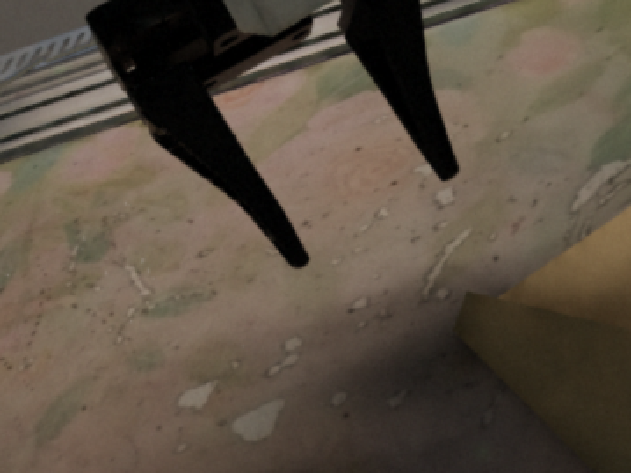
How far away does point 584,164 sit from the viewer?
0.465 metres

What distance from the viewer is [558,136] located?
486 millimetres

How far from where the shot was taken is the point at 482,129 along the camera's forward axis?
51.2cm

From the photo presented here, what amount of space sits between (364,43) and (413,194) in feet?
0.314

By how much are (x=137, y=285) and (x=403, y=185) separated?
12.7cm

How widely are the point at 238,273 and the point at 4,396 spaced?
111 millimetres

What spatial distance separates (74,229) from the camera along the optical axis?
1.920 ft

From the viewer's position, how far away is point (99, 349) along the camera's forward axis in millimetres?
502

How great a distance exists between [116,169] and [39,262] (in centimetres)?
6.9

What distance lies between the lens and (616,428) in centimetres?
34.2

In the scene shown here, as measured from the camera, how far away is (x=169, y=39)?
410mm

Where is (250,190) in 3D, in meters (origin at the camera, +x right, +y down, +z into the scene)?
(-0.021, -0.015, 0.376)

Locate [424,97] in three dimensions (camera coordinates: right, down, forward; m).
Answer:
(0.036, -0.046, 0.384)

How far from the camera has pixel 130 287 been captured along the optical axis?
0.527 m

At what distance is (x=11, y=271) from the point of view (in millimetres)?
578

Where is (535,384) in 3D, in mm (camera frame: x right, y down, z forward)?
(72, 48, 378)

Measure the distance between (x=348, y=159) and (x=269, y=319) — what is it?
0.100 metres
